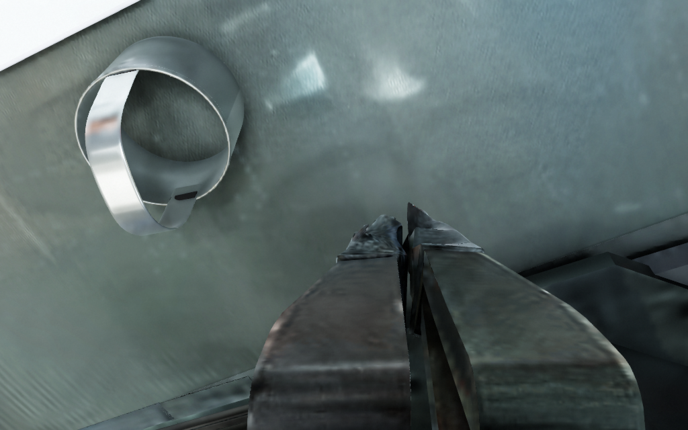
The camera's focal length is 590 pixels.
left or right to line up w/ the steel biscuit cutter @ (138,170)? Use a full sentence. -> Relative to the gripper, the steel biscuit cutter @ (138,170) is on the left.
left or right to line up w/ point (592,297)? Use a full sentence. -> Relative to the gripper, point (592,297) is on the right.
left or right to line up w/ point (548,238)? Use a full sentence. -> Relative to the gripper, point (548,238) is on the right.
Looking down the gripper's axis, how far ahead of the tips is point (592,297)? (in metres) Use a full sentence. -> Counting only the direction the gripper points, point (592,297) is ahead of the jaw tips by 0.075 metres.
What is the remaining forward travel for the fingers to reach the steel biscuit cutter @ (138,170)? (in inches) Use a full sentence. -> Looking down the gripper's axis, the fingertips are behind the steel biscuit cutter @ (138,170) by 3.5 inches.
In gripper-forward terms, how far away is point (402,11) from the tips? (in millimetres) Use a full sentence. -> Measured along the approach axis, the fingertips are short of point (402,11) by 105 millimetres.
